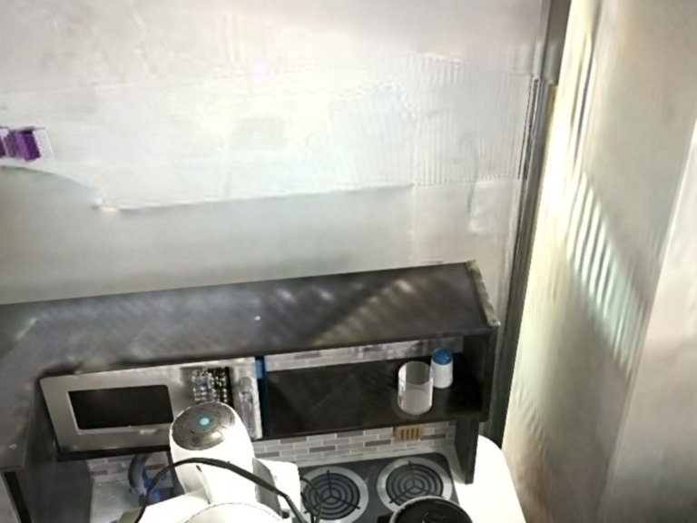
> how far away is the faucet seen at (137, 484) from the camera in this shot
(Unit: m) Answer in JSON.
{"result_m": 1.34}
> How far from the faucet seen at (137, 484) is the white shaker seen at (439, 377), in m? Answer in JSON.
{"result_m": 0.46}
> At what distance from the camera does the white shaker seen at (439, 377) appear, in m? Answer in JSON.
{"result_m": 1.35}
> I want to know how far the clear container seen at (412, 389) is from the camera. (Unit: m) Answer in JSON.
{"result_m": 1.29}
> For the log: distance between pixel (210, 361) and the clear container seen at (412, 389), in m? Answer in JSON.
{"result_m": 0.28}
